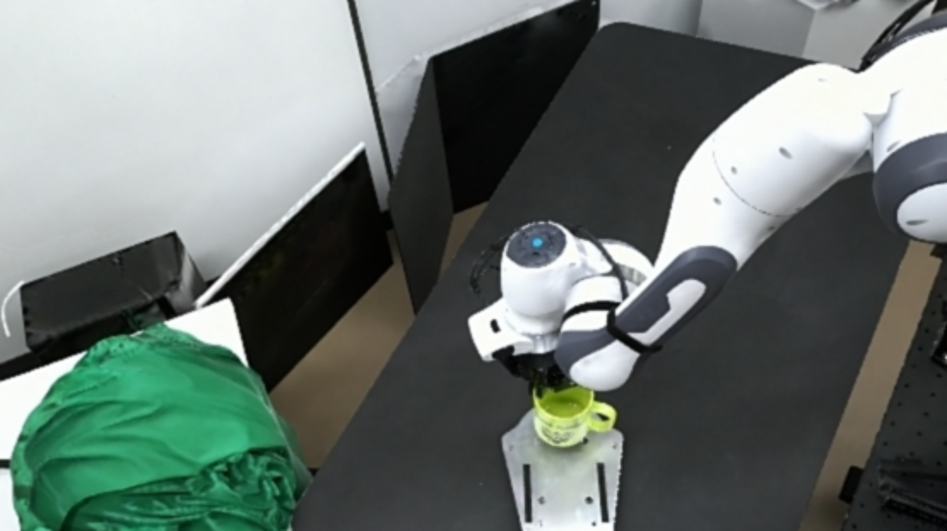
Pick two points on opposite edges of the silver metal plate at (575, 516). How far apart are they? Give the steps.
Actual size ≈ 15.4 cm
Opposite edges: (513, 490), (616, 490)
Size in pixels = 616 - 513 = 103 px
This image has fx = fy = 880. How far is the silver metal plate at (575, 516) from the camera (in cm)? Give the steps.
Distance from the camera = focal length * actual size / size in pixels = 880 * 15.4 / 103 = 131.6 cm
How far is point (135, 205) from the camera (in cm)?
225.1
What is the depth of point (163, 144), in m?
2.128
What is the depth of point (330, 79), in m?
2.135
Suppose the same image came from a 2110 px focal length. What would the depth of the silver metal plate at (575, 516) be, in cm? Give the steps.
Distance from the camera = focal length * actual size / size in pixels = 2110 * 15.4 / 103 = 315.5 cm
